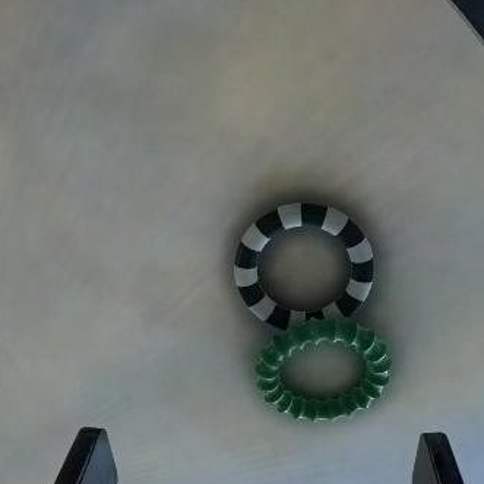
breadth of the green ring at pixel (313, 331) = 0.06 meters
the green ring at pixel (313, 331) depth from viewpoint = 0.23 meters
